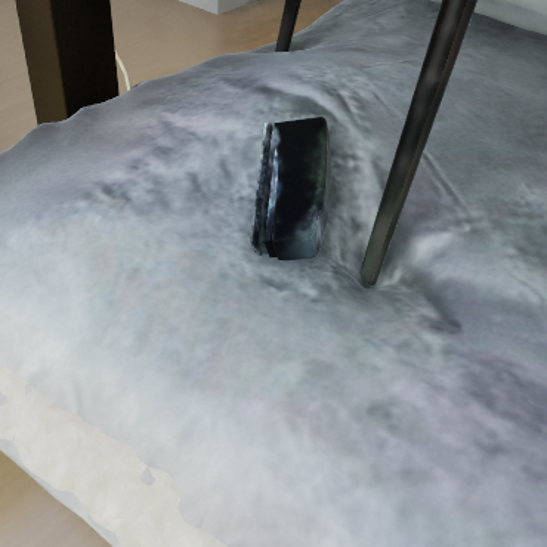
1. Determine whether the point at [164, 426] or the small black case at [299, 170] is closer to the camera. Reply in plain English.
It's the point at [164, 426].
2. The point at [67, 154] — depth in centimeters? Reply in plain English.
Maybe 73.4 cm.
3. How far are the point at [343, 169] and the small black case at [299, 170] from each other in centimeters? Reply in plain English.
Best guess: 5.9 cm.
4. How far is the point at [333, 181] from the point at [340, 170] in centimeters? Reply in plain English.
~1.6 cm
